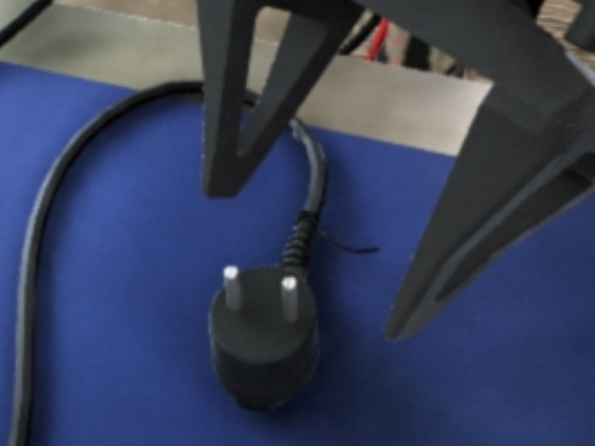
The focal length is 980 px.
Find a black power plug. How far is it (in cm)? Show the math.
Pixel: (251, 311)
Endpoints: (208, 320), (316, 315)
Apparent span = √((316 - 208)² + (320 - 315)²) = 108 px
Real span ≈ 3.0 cm
Depth = focal length · real span / apparent span = 980 · 3.0 / 108 = 27.2 cm
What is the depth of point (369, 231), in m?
0.332
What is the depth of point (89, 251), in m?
0.332
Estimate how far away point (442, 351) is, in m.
0.300
